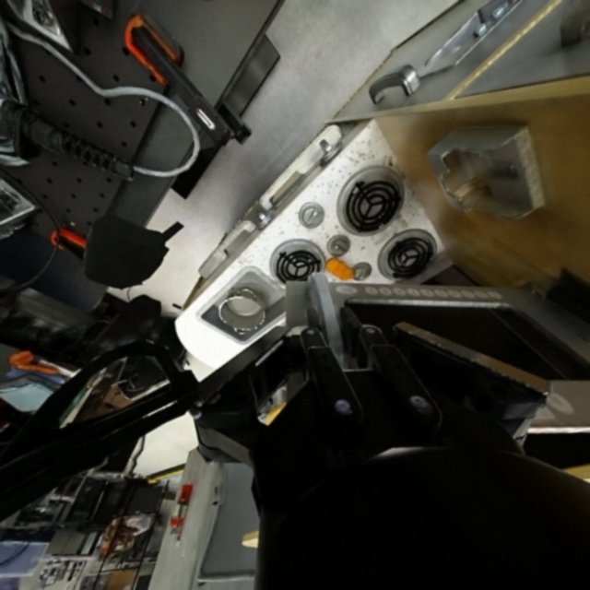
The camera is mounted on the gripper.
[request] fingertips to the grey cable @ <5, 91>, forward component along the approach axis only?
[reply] 108 mm
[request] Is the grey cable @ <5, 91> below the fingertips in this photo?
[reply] no
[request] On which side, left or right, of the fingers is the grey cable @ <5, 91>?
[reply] left
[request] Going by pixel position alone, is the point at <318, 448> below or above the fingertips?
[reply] below
